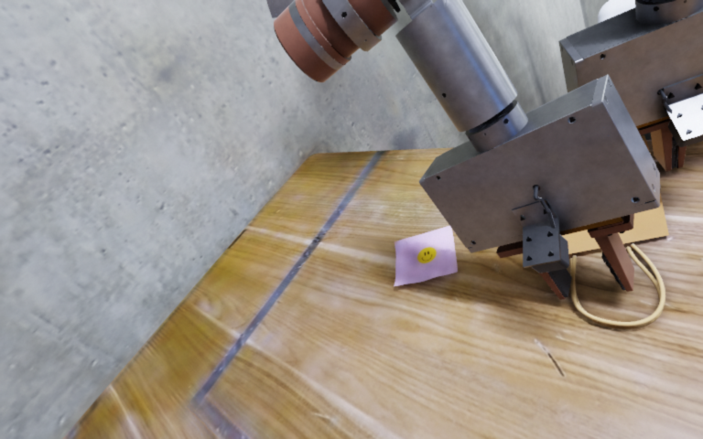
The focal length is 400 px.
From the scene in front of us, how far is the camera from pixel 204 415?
49.5 cm

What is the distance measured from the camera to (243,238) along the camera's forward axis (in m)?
0.769

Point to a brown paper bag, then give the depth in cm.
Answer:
[662, 298], 31.3 cm

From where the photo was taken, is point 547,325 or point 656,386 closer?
point 656,386

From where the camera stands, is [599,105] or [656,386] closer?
[599,105]

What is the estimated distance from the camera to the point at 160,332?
0.687m

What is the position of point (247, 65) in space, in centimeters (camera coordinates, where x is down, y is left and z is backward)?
(-29.2, 19.7, -76.1)

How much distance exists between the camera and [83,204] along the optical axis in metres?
0.622

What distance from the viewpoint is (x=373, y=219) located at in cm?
59.3

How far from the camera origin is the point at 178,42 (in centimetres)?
68.0

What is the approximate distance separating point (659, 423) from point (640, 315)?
0.273 feet

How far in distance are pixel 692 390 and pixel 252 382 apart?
423mm

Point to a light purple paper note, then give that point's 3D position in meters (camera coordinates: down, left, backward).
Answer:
(433,260), at (0.048, -0.097, -0.474)

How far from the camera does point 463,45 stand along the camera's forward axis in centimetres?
26.2

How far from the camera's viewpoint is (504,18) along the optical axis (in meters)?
1.281

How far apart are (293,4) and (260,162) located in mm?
545

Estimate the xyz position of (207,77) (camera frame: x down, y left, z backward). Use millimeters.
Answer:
(-254, 257, -717)

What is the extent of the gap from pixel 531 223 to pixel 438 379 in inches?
6.58

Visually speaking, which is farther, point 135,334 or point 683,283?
point 135,334
